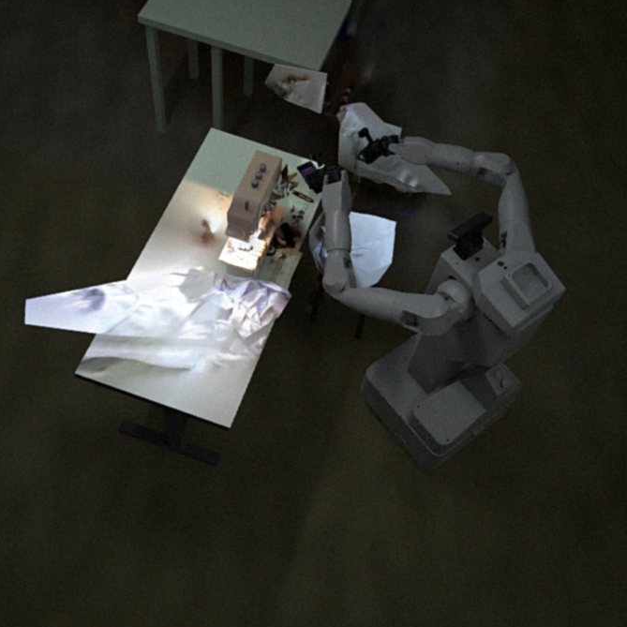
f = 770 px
How far away does point (514,224) sit from the point where this was shot? Use a full sentence.
Answer:
The depth at point (514,224) is 9.4 feet.
Depth to the sewing machine near (259,180), please. Use a full sentence.
Answer:
Seen from the camera, the sewing machine near (259,180) lies at a depth of 9.2 feet.
How far is point (497,309) to the white fabric near (250,314)? Use a full sentence.
Answer:
Taking depth into account, point (497,309) and the white fabric near (250,314) are 3.0 feet apart.
does the camera sit more than 21 feet from point (555,300)
Write 1 for yes and 0 for no.
Answer:
0
is the white fabric near (250,314) further away than 4 feet from cam
Write 1 for yes and 0 for no.
Answer:
1
